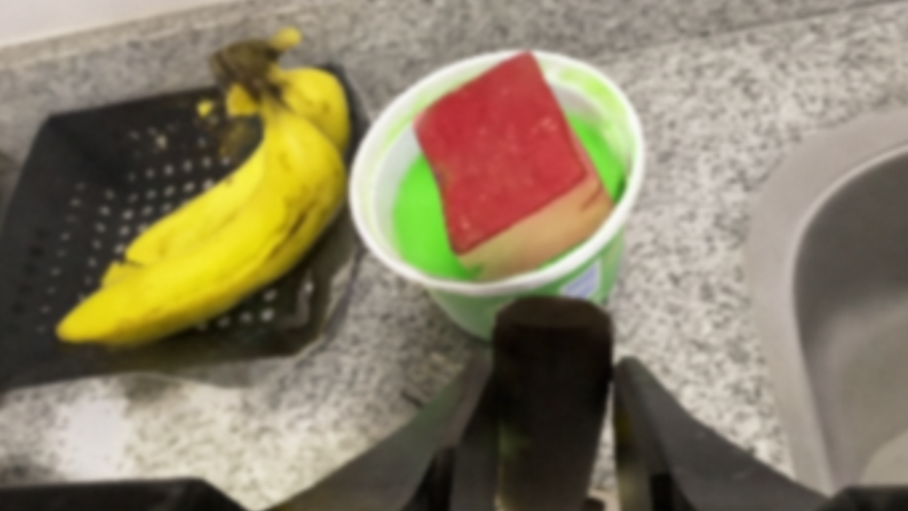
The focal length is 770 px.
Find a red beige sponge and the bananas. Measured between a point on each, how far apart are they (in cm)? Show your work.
Red beige sponge: pixel (528, 198), depth ≈ 34.5 cm
Bananas: pixel (243, 246), depth ≈ 42.2 cm
Gap across the image ≈ 16.1 cm
Depth gap = 42.2 - 34.5 = 7.7 cm
Straight-line distance = √(gap across the image² + depth gap²) = √(16.1² + 7.7²) = 17.8 cm
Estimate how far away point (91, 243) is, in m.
0.502
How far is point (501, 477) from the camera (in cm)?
16.3
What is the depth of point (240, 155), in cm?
52.0
